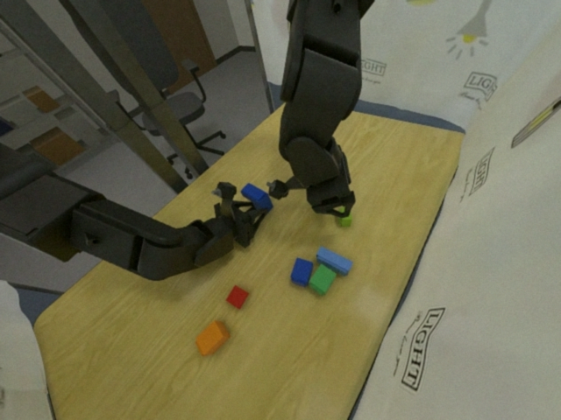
How far is the surface at x=53, y=64 from where the picture was taken, in millimetres?
Answer:
337
How far from the camera would you say the blue toy brick @ x=261, y=196 is, in millimetres?
Answer:
428
Can you tell me whether the orange brick @ x=220, y=336 or the red brick @ x=240, y=295 is closer to the camera?
Answer:
orange brick
How far does the camera sit from the light blue brick @ x=336, y=265, in millimetres?
Answer:
348
With the surface at x=292, y=412 as zero, what's the depth of the surface at x=447, y=123, in millimetres?
Answer:
277
